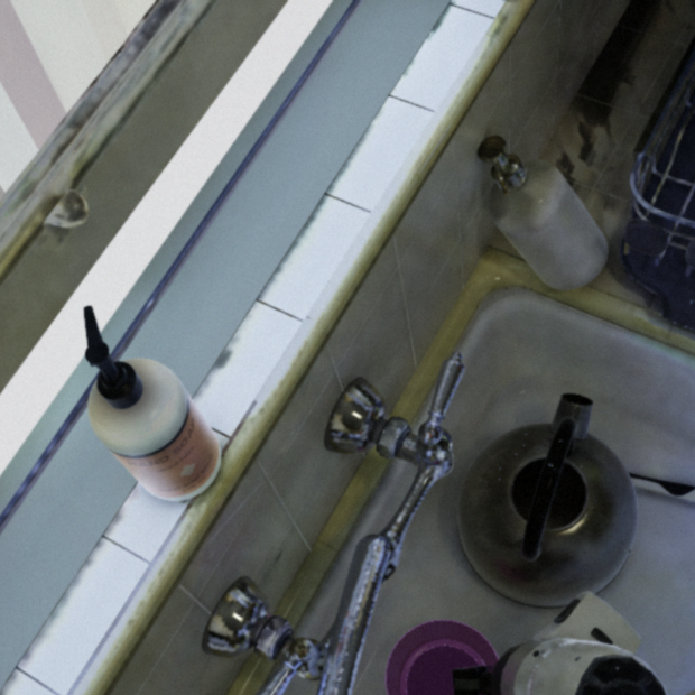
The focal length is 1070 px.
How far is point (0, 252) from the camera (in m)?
0.566
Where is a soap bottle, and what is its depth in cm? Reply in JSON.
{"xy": [169, 433], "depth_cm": 69.3}
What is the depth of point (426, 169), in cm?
88.7
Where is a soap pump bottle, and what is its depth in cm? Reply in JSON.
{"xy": [529, 212], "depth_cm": 99.4}
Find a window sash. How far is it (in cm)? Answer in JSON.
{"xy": [35, 246], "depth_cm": 57.4}
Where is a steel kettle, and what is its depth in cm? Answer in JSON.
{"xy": [554, 488], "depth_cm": 96.6}
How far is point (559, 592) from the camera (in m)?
1.085
